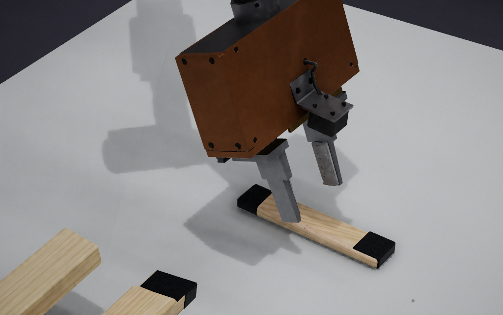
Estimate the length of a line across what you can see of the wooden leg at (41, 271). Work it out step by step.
Physical size ~ 3.8 cm
Edge pixels: (29, 256), (62, 297)
Apparent size = sqrt((62 - 29)**2 + (297 - 256)**2) = 53 px
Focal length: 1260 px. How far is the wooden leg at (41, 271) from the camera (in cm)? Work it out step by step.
Distance from the camera = focal length * physical size / apparent size = 1260 * 3.8 / 53 = 90.3 cm
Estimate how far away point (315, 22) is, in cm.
97.5
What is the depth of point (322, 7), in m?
0.983
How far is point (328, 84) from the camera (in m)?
0.991
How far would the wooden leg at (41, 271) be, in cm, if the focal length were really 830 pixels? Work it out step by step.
Distance from the camera = focal length * physical size / apparent size = 830 * 3.8 / 53 = 59.5 cm
